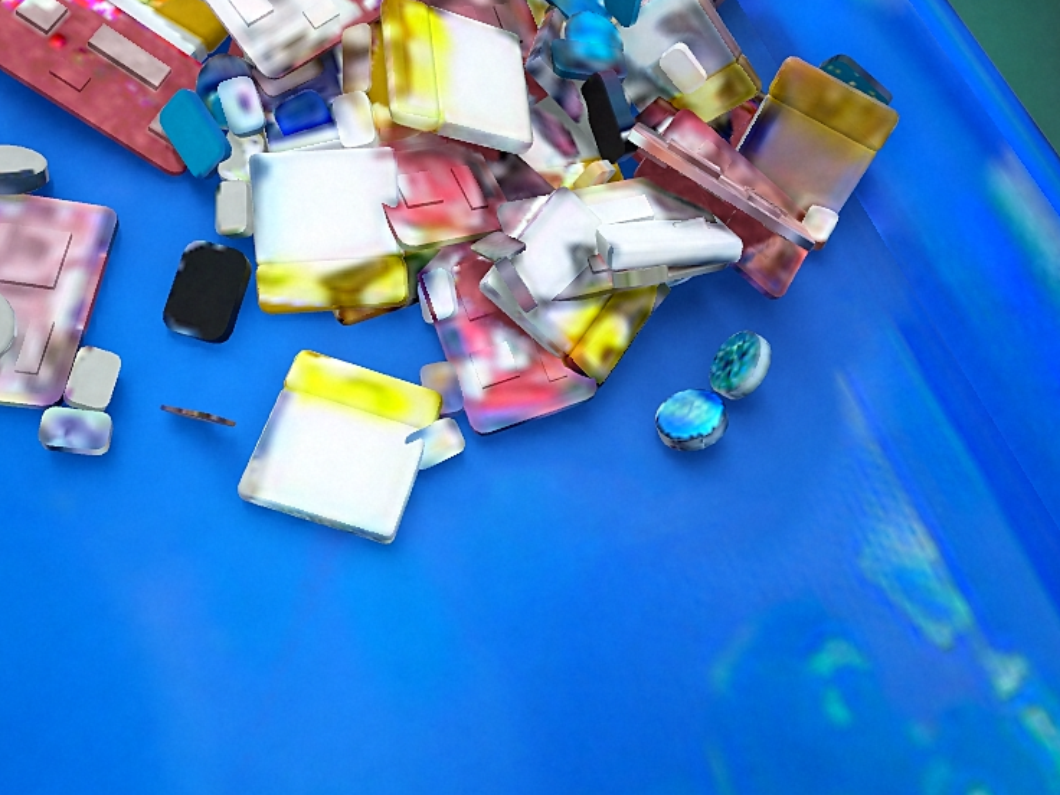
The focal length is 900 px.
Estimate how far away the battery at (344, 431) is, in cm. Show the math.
True size: about 2.0 cm
Opposite edges: (314, 522), (366, 368)
Size in the image = sqrt((366 - 314)^2 + (522 - 368)^2) = 163 px
Distance from the camera = focal length * true size / size in the image = 900 * 2.0 / 163 = 11.0 cm
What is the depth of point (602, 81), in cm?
12.3
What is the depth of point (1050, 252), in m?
0.12
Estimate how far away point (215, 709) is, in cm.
9.4
